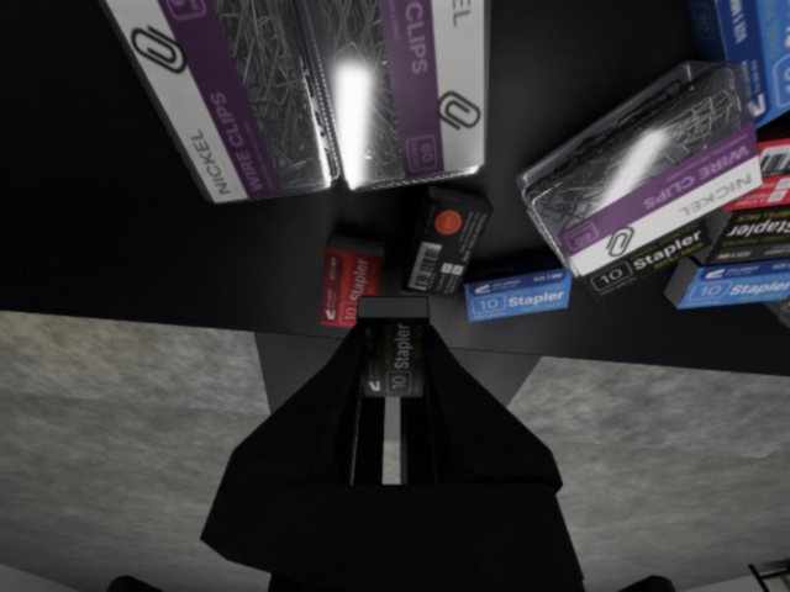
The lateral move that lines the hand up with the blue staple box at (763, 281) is 0.177 meters right.
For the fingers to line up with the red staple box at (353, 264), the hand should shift 0.019 meters left.
